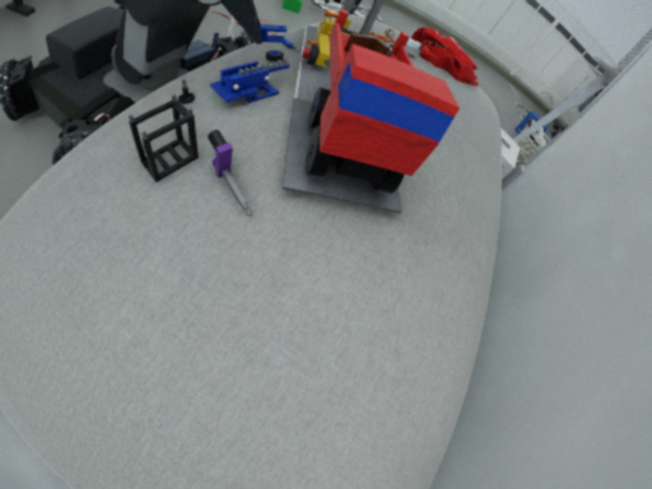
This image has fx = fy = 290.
Question: Tell which is farther away: the red garment at pixel <447, 51> or the lorry at pixel <397, 117>.
Answer: The red garment

Question: Depth-wise, the surface at <64, 403> or the blue bracket at pixel <280, 28>: which comes first?
Answer: The surface at <64, 403>

Question: I need to know if the surface at <219, 222> is closer than 100 mm to the camera. Answer yes or no.
Answer: No

